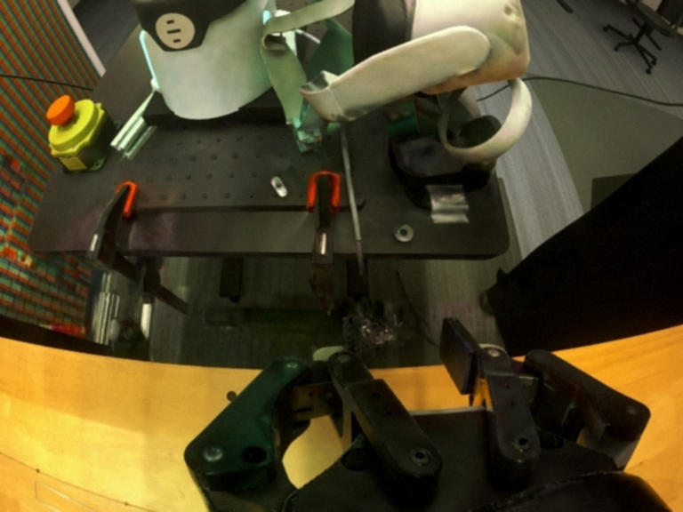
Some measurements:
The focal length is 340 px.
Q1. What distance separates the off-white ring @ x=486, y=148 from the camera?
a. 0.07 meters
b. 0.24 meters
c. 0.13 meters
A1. b.

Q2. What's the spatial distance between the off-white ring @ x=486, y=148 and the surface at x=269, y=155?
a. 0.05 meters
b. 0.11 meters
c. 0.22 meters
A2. c.

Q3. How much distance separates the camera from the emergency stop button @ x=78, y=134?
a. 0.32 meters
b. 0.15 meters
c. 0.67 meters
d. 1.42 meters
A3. a.

